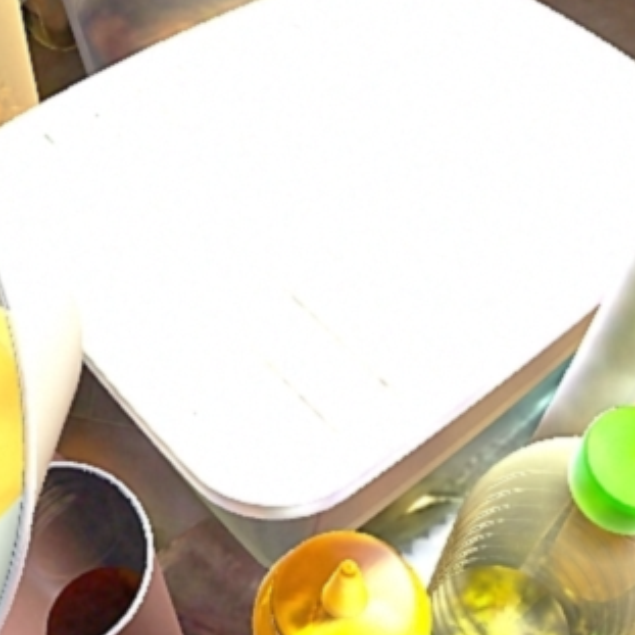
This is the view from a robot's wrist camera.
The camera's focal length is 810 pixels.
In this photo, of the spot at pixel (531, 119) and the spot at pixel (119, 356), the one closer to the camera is the spot at pixel (119, 356).
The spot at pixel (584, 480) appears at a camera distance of 198 mm.
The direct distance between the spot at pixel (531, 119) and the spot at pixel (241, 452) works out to 257 mm.
